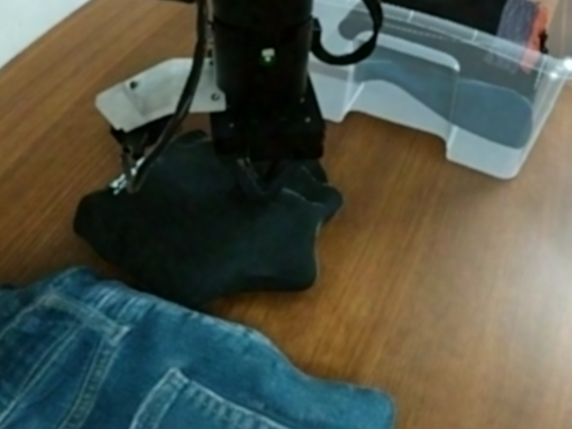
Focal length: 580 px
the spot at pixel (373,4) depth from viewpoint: 299 millimetres.
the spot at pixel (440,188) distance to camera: 490 millimetres.
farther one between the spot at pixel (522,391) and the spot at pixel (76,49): The spot at pixel (76,49).
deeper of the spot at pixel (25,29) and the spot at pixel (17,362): The spot at pixel (25,29).
